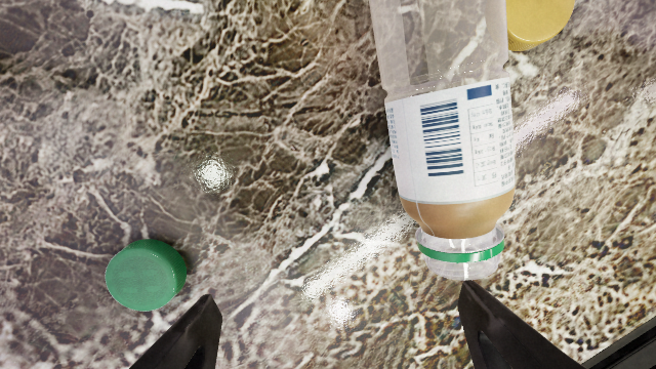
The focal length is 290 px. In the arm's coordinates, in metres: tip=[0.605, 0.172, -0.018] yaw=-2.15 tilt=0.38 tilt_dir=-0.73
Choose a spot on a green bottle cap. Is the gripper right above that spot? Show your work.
Green bottle cap: pixel (155, 269)
Where the gripper would land: (326, 226)
Gap right in the picture: about -0.097 m
Gap up in the picture: about -0.011 m
Picture right, in the arm's axes = (cos(yaw), sin(yaw)) = (cos(-2.15), sin(-2.15)) = (-0.547, -0.837)
Picture up, in the arm's axes = (-sin(yaw), cos(yaw)) = (0.837, -0.547)
Move = gap right * picture right + gap up * picture up = -0.097 * (-0.547, -0.837) + (-0.011) * (0.837, -0.547) = (0.044, 0.087) m
Goal = tip + move = (0.605, 0.172) + (0.044, 0.087) = (0.649, 0.259) m
Distance to move = sqrt(0.044^2 + 0.087^2) = 0.097 m
Lined up (within 0.02 m)? 0.097 >= 0.02, so no
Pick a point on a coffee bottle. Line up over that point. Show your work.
Coffee bottle: pixel (438, 132)
Where the gripper would land: (326, 226)
Gap right in the picture: about 0.047 m
Gap up in the picture: about 0.053 m
Picture right, in the arm's axes = (cos(yaw), sin(yaw)) = (cos(-2.15), sin(-2.15)) = (-0.547, -0.837)
Picture up, in the arm's axes = (-sin(yaw), cos(yaw)) = (0.837, -0.547)
Move = gap right * picture right + gap up * picture up = 0.047 * (-0.547, -0.837) + 0.053 * (0.837, -0.547) = (0.019, -0.068) m
Goal = tip + move = (0.605, 0.172) + (0.019, -0.068) = (0.624, 0.104) m
Distance to move = sqrt(0.019^2 + (-0.068)^2) = 0.071 m
Lined up before moving (within 0.02 m)? 0.071 >= 0.02, so no
